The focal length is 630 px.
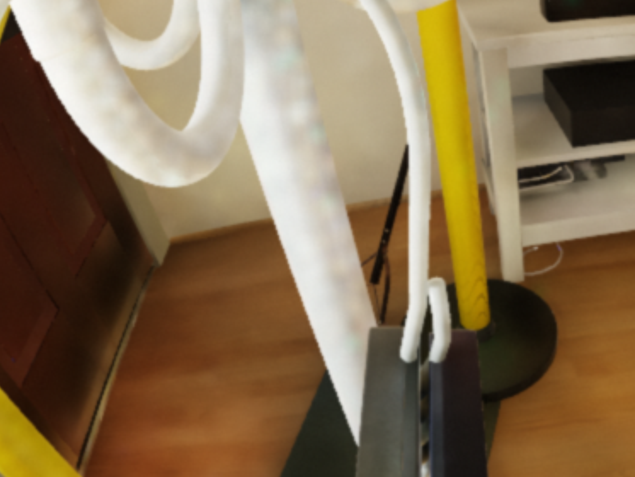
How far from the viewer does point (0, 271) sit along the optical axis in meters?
1.224

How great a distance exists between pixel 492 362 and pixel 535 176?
1.641ft

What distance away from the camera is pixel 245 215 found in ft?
6.419

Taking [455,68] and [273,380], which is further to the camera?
[273,380]

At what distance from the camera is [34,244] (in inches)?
53.29

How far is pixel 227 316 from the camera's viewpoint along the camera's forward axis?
5.415ft

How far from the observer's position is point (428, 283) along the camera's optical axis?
7.0cm

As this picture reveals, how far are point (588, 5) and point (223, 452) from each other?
46.20 inches

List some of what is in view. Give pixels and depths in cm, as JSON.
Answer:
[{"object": "white wire", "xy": [371, 5], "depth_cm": 5.1}, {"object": "white coat rack", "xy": [300, 171], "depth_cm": 30.2}]

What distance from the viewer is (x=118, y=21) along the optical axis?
1.608 m

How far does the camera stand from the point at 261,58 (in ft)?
0.880

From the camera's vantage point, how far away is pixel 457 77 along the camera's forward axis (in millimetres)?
964

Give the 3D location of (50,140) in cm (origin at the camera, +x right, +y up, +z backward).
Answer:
(-66.7, 25.4, -147.2)

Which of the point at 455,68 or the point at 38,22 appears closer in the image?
the point at 38,22

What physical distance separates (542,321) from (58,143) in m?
1.238

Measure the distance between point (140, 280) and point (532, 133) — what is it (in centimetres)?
116.1

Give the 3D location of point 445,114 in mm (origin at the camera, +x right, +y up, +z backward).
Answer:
(203, 204, -1002)
